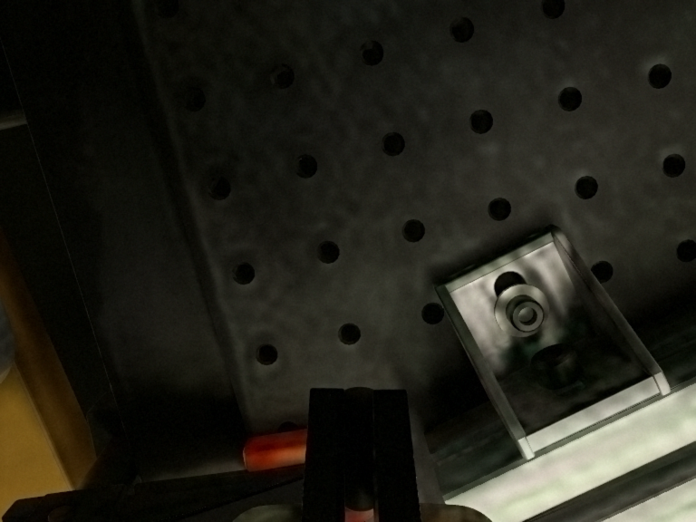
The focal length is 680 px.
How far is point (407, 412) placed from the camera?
127mm

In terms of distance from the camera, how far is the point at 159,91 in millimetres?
187

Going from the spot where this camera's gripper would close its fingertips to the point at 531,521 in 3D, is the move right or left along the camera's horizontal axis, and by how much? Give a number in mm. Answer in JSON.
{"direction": "right", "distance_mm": 47}

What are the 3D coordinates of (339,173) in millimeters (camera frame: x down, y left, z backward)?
(-25, 2, -192)

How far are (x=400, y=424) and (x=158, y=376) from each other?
0.379ft

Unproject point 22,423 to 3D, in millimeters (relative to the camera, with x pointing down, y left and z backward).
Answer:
(57, 113, -235)

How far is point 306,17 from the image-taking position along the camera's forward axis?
18.4 cm

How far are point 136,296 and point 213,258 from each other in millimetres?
33

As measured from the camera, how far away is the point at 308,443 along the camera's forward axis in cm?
11.9

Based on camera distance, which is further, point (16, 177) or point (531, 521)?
point (16, 177)

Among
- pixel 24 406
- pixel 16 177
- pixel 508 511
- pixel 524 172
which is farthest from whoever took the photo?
pixel 16 177

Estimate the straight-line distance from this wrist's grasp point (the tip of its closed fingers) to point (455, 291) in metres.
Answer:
0.066

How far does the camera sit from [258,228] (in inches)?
7.66

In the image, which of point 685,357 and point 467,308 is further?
point 467,308

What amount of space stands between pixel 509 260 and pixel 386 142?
50 mm

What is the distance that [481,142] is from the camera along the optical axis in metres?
0.191

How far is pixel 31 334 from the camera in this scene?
0.246 metres

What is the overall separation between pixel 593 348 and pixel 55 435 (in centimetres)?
18.4

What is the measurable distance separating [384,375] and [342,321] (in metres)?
0.021

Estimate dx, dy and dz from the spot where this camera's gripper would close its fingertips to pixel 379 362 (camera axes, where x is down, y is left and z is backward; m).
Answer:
(-0.004, -0.007, -0.064)

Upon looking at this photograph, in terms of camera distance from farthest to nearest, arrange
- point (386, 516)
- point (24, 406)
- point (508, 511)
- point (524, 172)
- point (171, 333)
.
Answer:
point (24, 406), point (171, 333), point (524, 172), point (508, 511), point (386, 516)

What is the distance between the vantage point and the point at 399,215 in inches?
7.65

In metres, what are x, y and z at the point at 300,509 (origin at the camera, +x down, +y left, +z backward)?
(0.040, 0.008, -0.110)

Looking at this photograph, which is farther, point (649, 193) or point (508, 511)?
point (649, 193)

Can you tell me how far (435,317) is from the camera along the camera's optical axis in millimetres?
204

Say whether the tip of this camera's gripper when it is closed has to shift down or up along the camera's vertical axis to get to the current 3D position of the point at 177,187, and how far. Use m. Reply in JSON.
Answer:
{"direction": "up", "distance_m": 0.055}

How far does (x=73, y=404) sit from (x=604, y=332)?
193 mm
